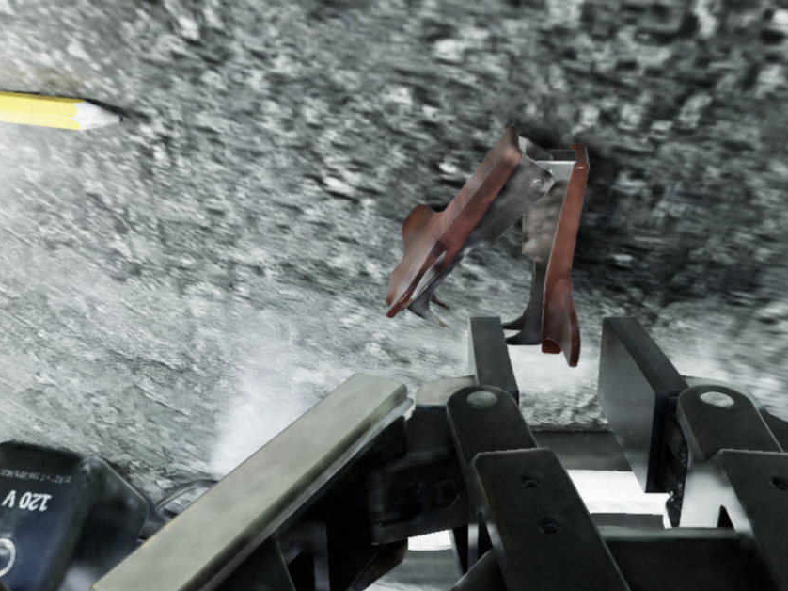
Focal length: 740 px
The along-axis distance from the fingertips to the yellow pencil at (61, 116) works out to 2.9 cm.
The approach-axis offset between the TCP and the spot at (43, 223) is 7.6 cm.
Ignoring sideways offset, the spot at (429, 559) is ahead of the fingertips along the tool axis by 7.4 cm.
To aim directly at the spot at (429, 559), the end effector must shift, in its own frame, down.
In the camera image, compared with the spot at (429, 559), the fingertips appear higher.
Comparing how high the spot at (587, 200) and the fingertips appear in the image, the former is higher.
